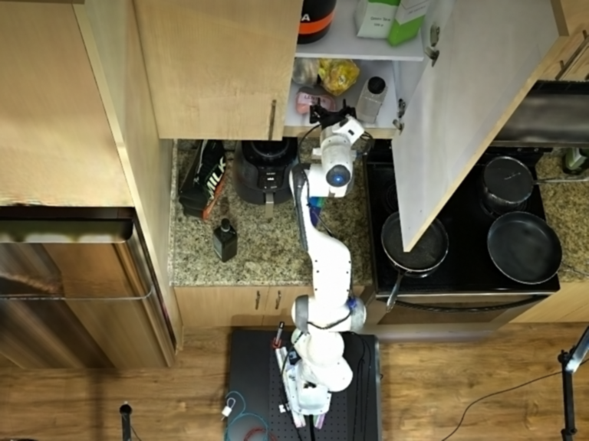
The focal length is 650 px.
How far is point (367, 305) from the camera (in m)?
2.732
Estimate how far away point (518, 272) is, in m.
2.634
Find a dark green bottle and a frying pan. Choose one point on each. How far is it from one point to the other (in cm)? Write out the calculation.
Dark green bottle: at (222, 240), depth ≈ 239.9 cm
Frying pan: at (537, 252), depth ≈ 267.9 cm
Difference in the image plane ≈ 127.5 cm
Depth difference = 267.9 - 239.9 = 28.0 cm
Straight-line distance = √(difference in the image plane² + depth difference²) = √(127.5² + 28.0²) = 130.5 cm
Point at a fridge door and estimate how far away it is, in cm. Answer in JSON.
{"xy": [72, 343], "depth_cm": 271.1}
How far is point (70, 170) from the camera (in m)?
1.522
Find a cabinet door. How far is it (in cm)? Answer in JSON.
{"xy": [482, 85], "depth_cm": 143.2}
